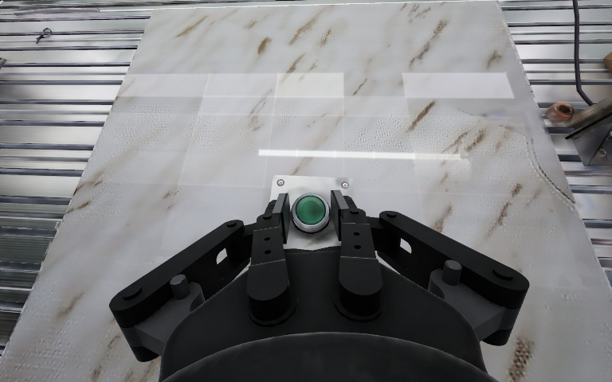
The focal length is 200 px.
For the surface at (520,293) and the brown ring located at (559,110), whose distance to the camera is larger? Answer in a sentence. Of the pair the surface at (520,293) and the brown ring located at (559,110), the one farther out is the brown ring located at (559,110).
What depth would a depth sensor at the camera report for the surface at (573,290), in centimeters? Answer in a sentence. The z-distance from the camera to the surface at (573,290) is 20.2 centimeters.
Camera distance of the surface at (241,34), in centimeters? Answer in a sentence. Measured from the camera, the surface at (241,34) is 35.4 centimeters away.
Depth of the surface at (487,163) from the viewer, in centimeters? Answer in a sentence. Looking through the camera, the surface at (487,163) is about 25.1 centimeters away.
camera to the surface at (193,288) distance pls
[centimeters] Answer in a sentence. Relative to the camera, the surface at (193,288) sits at a depth of 7.8 centimeters.
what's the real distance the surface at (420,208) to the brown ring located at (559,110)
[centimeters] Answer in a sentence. Taking depth into account, the surface at (420,208) and the brown ring located at (559,110) are 23.7 centimeters apart.
